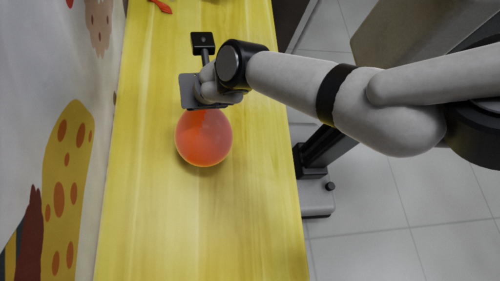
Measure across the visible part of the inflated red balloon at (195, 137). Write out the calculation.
Actual span: about 12.8 cm
Edges: (174, 138), (233, 137)
Apparent span = sqrt((233 - 174)^2 + (138 - 137)^2) = 59 px
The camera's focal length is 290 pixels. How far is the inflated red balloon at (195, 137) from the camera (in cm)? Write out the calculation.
Depth = focal length * actual span / apparent span = 290 * 12.8 / 59 = 62.9 cm
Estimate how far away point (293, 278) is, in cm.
63.8
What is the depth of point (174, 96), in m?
0.76
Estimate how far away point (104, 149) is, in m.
0.62
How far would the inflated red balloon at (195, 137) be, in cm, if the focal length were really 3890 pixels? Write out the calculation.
Depth = focal length * actual span / apparent span = 3890 * 12.8 / 59 = 843.9 cm
